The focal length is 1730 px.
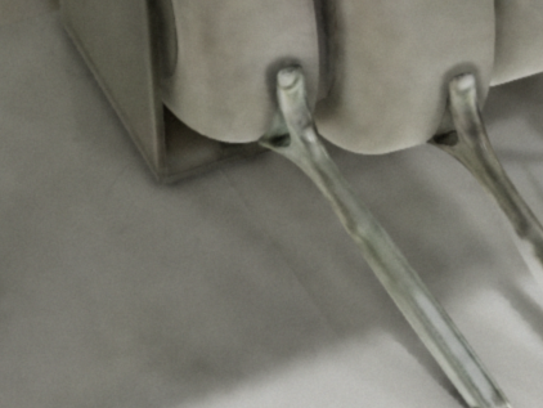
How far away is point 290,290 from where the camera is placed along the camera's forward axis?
983 millimetres

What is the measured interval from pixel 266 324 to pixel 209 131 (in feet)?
0.39

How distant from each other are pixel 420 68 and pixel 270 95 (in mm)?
89

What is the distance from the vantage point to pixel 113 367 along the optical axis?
3.093ft

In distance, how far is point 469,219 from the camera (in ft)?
3.36

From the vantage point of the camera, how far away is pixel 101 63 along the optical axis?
108.7cm

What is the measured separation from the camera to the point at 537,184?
1.04 m

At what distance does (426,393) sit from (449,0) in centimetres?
21.2

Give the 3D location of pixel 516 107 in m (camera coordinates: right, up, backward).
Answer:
(0.155, 0.061, -1.094)

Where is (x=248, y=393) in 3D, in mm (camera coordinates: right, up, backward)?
(-12, -102, -930)

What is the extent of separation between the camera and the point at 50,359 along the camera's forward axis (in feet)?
3.11

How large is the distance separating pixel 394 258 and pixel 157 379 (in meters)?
0.14

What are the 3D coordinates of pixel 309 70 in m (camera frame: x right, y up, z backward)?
(0.020, 0.072, -0.927)

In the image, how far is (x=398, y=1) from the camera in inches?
34.08

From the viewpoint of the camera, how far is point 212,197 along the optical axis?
3.403ft

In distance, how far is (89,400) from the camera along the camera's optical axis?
92.6 centimetres

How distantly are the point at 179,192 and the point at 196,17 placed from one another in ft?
0.53

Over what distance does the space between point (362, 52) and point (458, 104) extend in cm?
6.3
